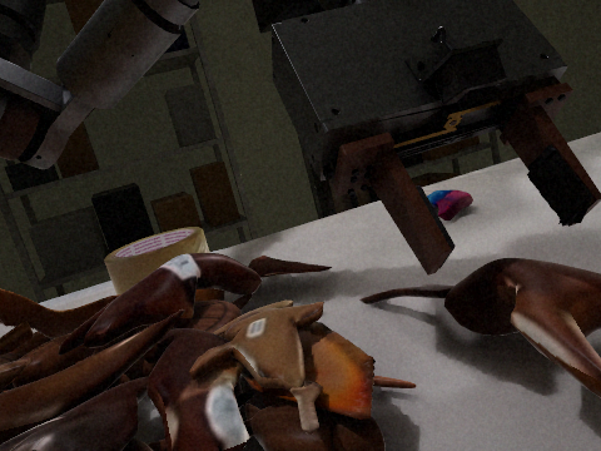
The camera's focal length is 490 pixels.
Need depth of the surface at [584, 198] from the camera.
about 23.8 cm

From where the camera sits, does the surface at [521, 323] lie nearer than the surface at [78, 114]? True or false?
true

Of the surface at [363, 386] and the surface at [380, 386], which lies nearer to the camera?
the surface at [363, 386]

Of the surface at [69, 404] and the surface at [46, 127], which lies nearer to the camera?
the surface at [69, 404]

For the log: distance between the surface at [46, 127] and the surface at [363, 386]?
about 38.4 cm

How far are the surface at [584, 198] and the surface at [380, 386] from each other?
about 13.7 cm

